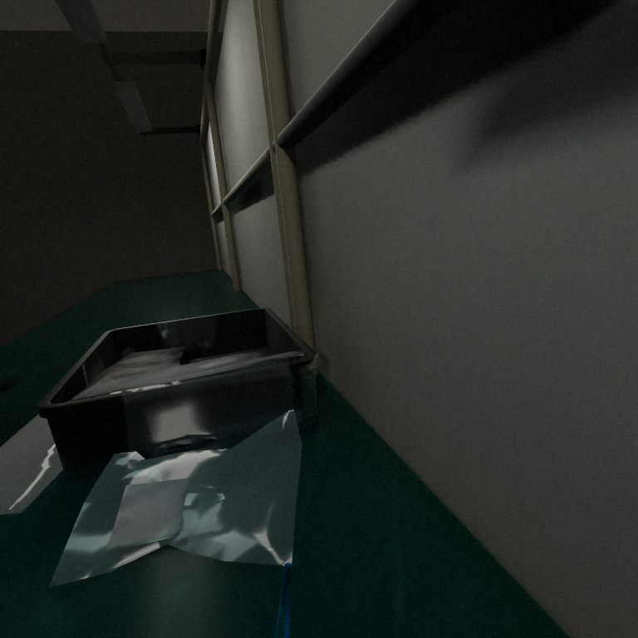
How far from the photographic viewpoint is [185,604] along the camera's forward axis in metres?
0.292

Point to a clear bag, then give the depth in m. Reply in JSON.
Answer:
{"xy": [198, 490], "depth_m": 0.379}

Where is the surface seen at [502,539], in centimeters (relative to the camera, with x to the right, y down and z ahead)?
(12.1, 14.5, 29.2)

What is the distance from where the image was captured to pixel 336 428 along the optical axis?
51.8 centimetres

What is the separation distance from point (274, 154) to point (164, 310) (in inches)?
38.18

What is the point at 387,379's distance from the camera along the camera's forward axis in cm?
44.4

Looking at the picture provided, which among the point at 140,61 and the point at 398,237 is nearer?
the point at 398,237

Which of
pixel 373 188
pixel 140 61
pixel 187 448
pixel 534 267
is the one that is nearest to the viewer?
pixel 534 267

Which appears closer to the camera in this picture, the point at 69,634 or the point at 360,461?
the point at 69,634

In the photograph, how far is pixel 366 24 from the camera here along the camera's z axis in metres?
0.374

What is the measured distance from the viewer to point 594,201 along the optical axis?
0.623 ft

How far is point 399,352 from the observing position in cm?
40.5

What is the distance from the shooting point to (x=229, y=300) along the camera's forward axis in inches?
61.89

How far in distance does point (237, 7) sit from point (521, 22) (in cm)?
96.9

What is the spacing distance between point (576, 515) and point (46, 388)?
32.43 inches

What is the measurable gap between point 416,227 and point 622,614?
10.12 inches

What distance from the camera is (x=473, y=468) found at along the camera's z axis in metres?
0.314

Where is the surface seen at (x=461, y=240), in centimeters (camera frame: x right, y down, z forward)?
(9.2, -5.1, 28.8)
